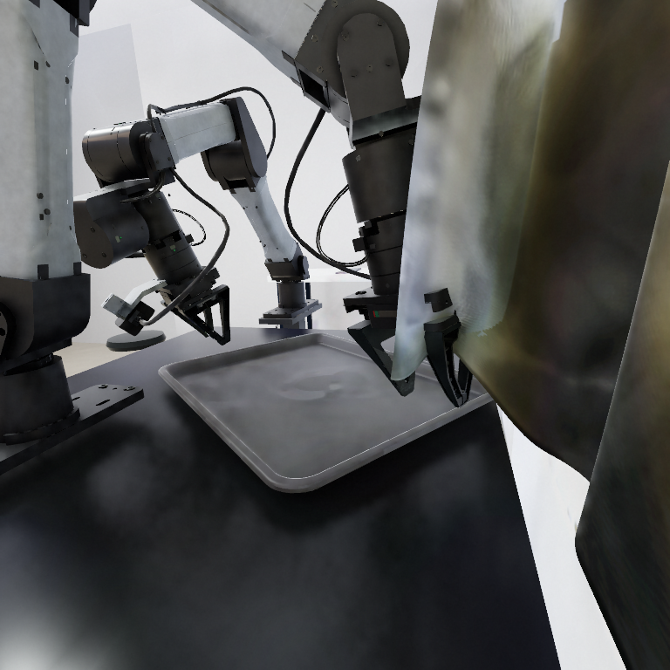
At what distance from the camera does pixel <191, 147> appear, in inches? approx. 20.3 in
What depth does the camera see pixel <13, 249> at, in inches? approx. 11.0 in
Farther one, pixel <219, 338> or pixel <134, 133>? pixel <219, 338>
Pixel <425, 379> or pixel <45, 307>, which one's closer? pixel <45, 307>
